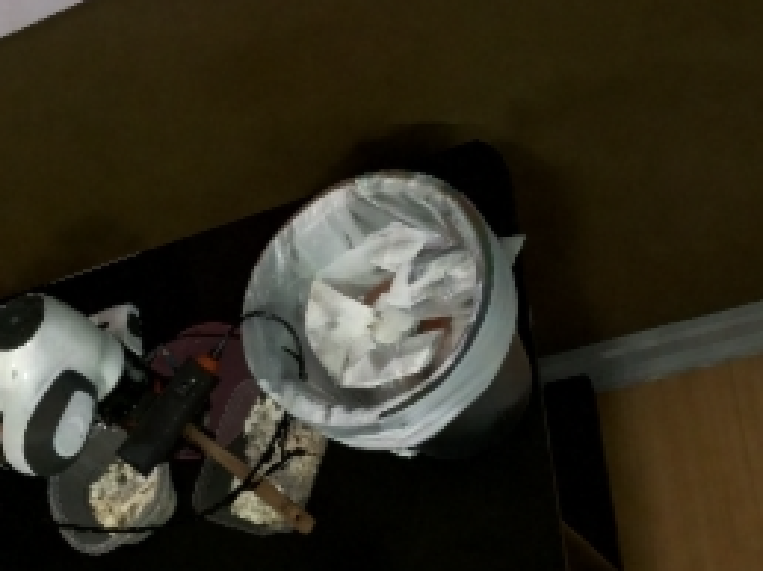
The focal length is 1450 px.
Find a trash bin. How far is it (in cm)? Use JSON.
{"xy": [492, 400], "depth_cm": 157.4}
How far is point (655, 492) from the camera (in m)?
2.322
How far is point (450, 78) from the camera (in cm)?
170.9
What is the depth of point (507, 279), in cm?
146.7
